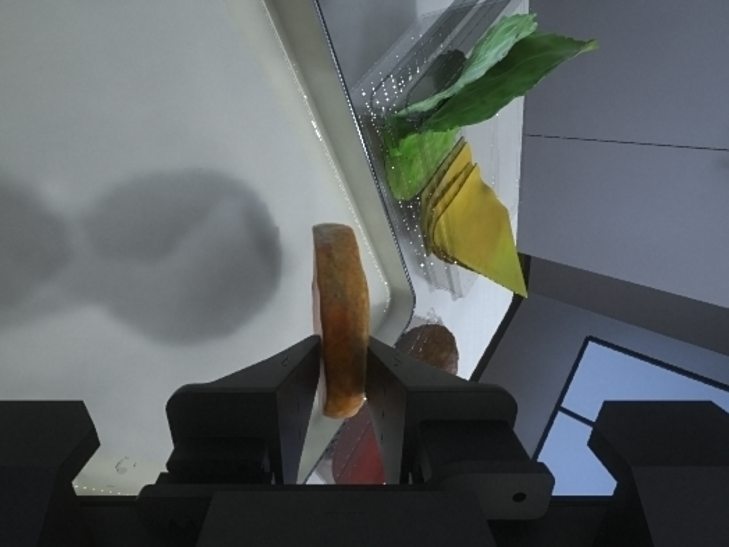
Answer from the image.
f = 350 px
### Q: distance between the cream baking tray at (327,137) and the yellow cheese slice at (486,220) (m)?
0.191

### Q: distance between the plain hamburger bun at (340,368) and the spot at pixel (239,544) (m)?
0.081

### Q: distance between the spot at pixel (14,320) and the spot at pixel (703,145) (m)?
0.915

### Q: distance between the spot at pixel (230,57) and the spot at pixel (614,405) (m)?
0.198

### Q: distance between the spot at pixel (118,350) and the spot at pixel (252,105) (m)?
0.142

